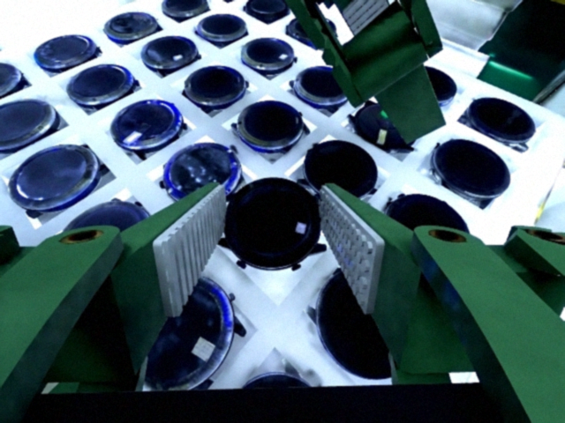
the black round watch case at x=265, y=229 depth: 114 mm
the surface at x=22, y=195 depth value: 138 mm
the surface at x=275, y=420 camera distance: 19 mm
